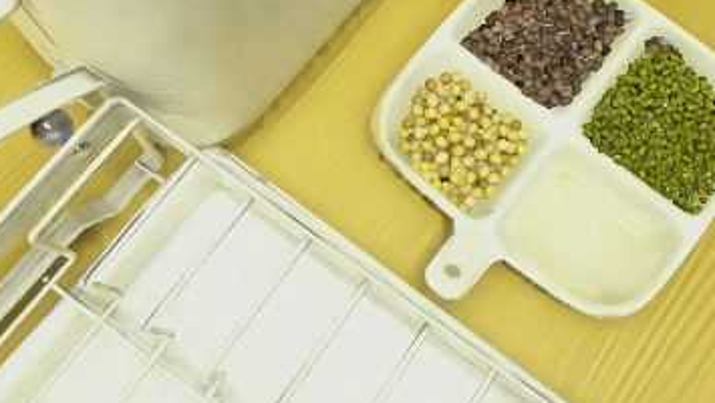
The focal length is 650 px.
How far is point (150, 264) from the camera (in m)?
0.305
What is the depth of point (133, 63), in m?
0.235
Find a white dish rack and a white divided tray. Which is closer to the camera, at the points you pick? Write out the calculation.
White dish rack: pixel (51, 180), depth ≈ 24.7 cm
White divided tray: pixel (558, 184), depth ≈ 33.6 cm
Compare the depths: 24.7 < 33.6
Closer to the camera: white dish rack
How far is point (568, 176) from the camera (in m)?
0.336
